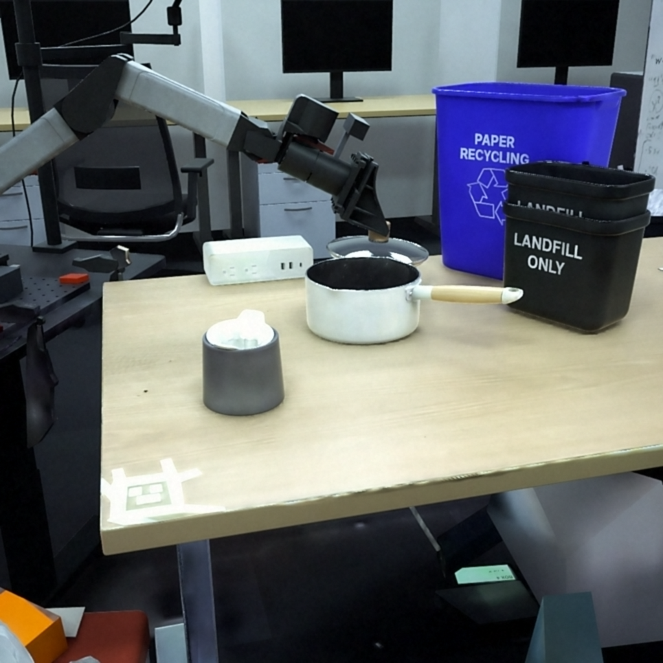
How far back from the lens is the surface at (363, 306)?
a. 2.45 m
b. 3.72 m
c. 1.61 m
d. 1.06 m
d
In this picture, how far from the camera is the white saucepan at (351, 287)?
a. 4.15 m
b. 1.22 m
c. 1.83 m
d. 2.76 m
b
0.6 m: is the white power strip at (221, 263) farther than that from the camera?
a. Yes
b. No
a
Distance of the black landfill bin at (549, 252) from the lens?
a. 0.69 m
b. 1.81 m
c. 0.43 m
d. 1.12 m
d
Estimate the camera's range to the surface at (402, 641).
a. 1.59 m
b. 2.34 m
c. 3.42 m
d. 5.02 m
a
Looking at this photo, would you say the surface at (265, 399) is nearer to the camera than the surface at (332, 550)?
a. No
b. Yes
b
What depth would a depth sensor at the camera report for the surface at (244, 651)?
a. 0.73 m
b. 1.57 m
b
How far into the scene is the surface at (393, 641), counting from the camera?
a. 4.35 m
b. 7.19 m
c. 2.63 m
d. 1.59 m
d
